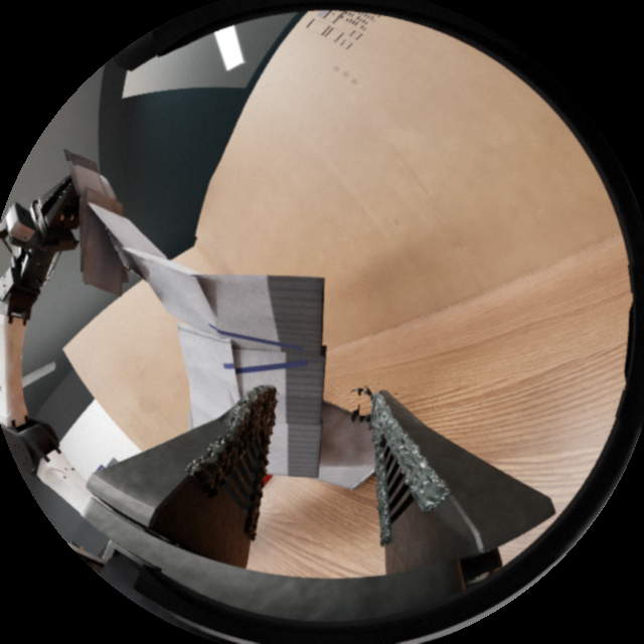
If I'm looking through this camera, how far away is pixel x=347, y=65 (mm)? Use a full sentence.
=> Measured from the camera, pixel x=347, y=65 is 251 mm away.
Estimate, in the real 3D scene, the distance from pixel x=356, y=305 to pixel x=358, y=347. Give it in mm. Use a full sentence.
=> The segment joining pixel x=356, y=305 and pixel x=358, y=347 has a length of 131 mm.
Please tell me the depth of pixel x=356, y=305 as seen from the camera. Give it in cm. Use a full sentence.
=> The range from the camera to pixel x=356, y=305 is 65.5 cm.
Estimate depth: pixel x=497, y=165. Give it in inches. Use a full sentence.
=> Relative to the camera, pixel x=497, y=165 sits at a depth of 10.1 in.
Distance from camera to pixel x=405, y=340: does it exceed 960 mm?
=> No
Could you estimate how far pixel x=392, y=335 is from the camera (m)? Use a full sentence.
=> Pixel x=392, y=335 is at a depth of 0.595 m.
